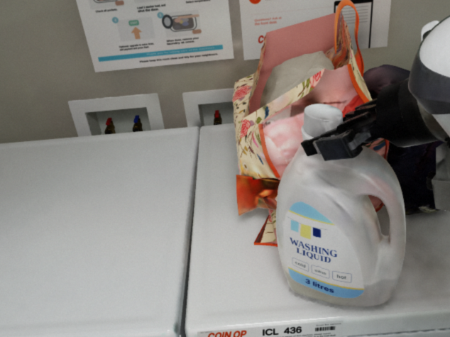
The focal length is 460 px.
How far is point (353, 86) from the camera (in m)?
0.682
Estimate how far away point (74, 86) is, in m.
1.362
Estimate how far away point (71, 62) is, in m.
1.324
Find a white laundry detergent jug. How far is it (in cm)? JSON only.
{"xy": [343, 260], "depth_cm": 65.1}
